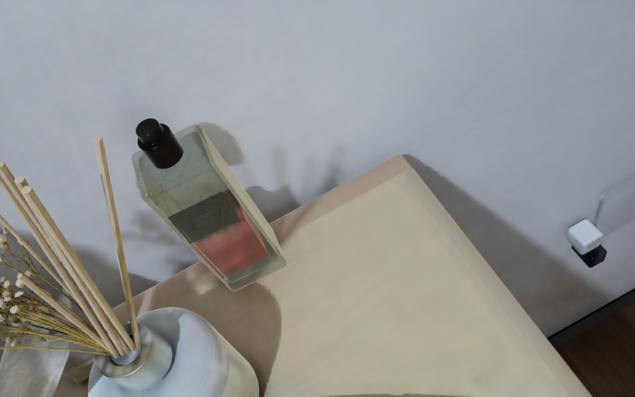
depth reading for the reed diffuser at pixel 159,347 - 0.293 m
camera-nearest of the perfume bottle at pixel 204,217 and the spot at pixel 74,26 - the spot at pixel 74,26
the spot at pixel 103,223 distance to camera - 0.398 m
